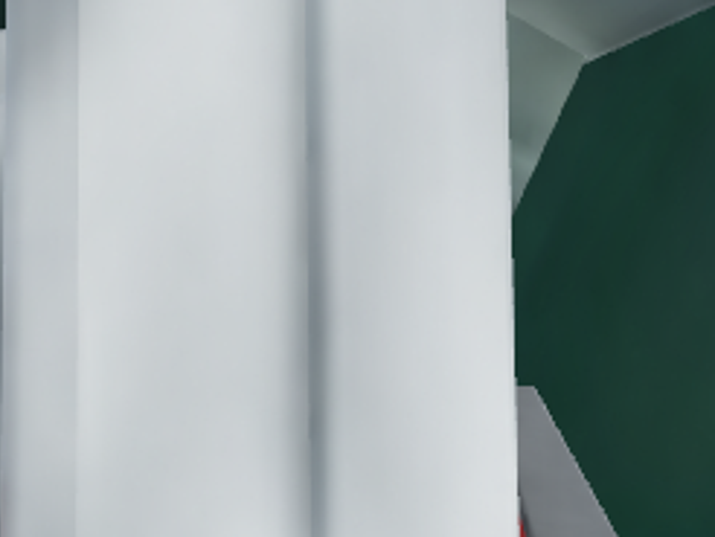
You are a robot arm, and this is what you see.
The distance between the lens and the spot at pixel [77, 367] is one hundred one millimetres.
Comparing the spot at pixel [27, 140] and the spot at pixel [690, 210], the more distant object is the spot at pixel [690, 210].
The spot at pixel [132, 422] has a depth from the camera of one hundred three millimetres.
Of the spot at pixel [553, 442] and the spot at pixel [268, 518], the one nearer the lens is the spot at pixel [268, 518].
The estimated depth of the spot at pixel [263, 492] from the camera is one hundred seven millimetres.
